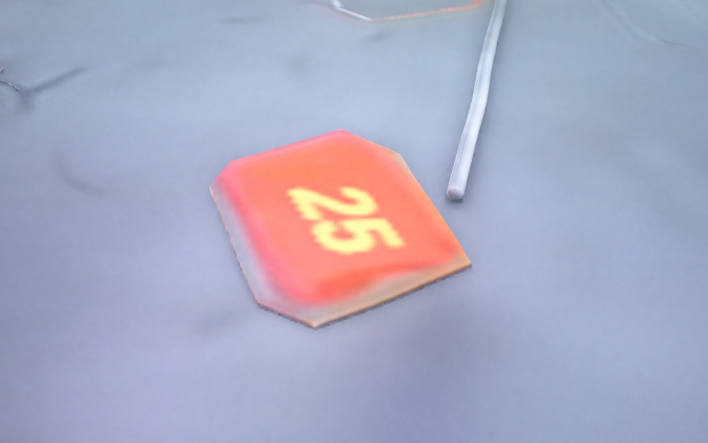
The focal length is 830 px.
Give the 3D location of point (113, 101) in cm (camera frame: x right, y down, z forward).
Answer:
(-8.0, -4.0, 27.6)

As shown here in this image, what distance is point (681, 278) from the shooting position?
0.207m

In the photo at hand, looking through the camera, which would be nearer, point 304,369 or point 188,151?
point 304,369

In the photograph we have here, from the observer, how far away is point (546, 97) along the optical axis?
27.4 cm

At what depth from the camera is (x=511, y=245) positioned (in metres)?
0.217

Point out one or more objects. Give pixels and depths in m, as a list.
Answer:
- long thin tube [495,28]: 0.303 m
- orange tag [301,225]: 0.222 m

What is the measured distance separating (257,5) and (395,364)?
0.192m

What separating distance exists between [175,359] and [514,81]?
15.5 centimetres

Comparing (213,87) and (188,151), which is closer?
(188,151)

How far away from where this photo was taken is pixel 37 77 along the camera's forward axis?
28.9cm

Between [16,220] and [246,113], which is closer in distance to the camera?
[16,220]

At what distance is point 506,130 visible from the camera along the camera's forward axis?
10.20 inches

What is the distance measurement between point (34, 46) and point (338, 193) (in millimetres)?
147

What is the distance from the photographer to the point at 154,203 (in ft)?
0.764

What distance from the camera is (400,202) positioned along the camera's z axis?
229mm

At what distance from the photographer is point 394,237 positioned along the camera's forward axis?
0.218 m

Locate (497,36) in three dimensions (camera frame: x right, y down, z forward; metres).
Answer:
(0.052, -0.068, 0.301)
